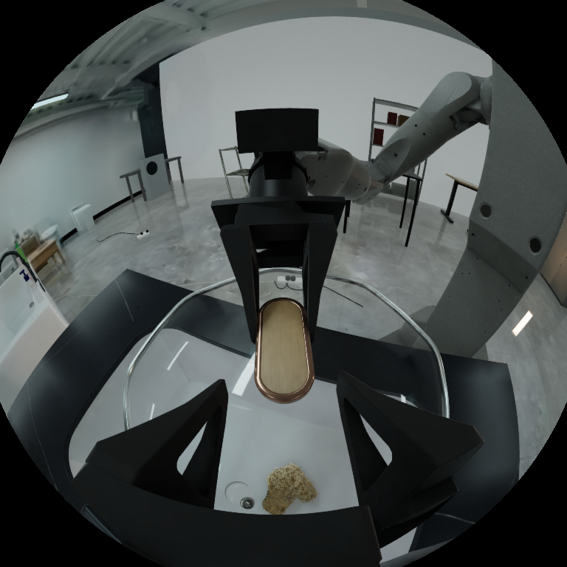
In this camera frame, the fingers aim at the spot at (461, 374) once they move down.
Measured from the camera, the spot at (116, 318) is 298 mm away.
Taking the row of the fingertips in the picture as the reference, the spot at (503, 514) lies below it.
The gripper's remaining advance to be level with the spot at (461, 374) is 75 mm.
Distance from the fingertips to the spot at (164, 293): 332 mm.
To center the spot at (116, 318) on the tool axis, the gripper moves 300 mm to the left and 63 mm down.
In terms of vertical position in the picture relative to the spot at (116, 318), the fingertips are further down.
